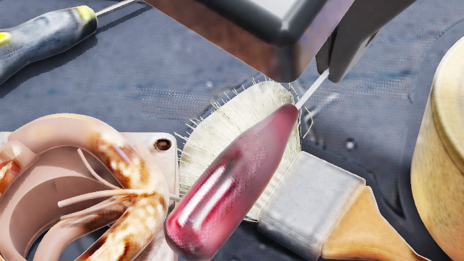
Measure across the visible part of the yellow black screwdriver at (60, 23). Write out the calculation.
True size ≈ 1.7 cm
Opposite edges: (54, 11), (72, 46)
Size in pixels = √((72 - 54)² + (46 - 11)²) = 39 px
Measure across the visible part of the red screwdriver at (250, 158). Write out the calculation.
True size ≈ 1.6 cm
Opposite edges: (230, 142), (272, 176)
Size in pixels = √((272 - 230)² + (176 - 142)²) = 54 px
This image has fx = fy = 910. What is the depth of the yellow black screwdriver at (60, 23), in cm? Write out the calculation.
Depth = focal length · true size / size in pixels = 910 · 1.7 / 39 = 39.7 cm
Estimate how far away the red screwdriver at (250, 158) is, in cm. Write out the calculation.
Depth = focal length · true size / size in pixels = 910 · 1.6 / 54 = 27.0 cm
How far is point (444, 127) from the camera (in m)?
0.33
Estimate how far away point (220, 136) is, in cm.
36.7
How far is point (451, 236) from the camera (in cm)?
34.1
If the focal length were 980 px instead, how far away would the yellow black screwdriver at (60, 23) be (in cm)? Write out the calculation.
Depth = focal length · true size / size in pixels = 980 · 1.7 / 39 = 42.7 cm
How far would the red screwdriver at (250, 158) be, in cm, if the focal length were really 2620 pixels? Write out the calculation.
Depth = focal length · true size / size in pixels = 2620 · 1.6 / 54 = 77.6 cm
